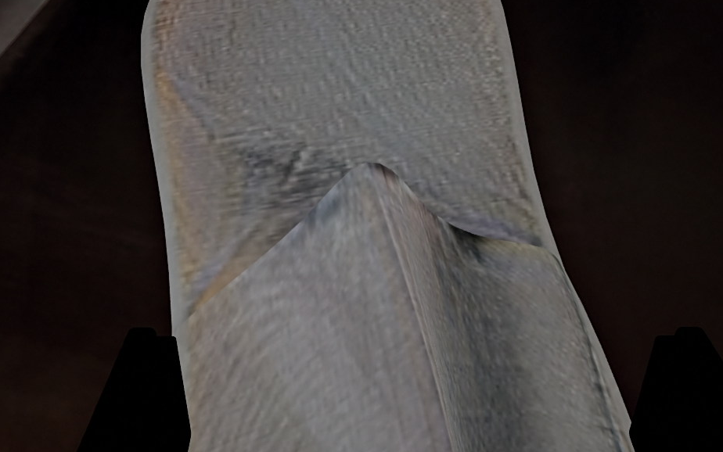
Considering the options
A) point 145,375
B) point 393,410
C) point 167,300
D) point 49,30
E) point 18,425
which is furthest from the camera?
point 49,30

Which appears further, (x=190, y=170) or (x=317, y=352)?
(x=190, y=170)

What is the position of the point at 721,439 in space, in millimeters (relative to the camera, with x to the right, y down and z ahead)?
(47, 28, 108)

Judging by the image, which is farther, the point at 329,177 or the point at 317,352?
the point at 329,177

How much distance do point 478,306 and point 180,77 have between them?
0.413 feet

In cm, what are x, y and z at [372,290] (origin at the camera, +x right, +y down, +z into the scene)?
(0.2, 1.2, 15.8)

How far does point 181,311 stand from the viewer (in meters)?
0.205

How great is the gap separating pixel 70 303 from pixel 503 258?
4.66 inches

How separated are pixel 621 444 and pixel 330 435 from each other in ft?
0.230

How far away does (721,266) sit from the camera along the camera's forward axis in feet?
0.767

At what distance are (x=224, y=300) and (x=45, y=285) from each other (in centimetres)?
6.8

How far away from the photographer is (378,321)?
15.7cm

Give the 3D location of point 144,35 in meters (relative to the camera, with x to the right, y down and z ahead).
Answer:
(-0.070, -0.062, 0.265)

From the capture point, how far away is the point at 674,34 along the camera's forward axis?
0.936 feet

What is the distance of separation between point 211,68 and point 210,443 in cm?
12.2

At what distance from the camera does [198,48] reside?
0.259 meters

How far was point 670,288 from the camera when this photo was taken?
0.229 m

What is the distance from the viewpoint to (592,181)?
25.0 centimetres

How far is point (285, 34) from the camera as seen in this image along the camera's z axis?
0.261 meters

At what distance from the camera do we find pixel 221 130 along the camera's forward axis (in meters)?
0.238

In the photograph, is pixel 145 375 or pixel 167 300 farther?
pixel 167 300

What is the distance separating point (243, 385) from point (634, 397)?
3.99 inches

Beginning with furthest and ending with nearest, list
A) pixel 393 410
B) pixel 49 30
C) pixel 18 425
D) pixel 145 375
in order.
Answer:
pixel 49 30
pixel 18 425
pixel 393 410
pixel 145 375
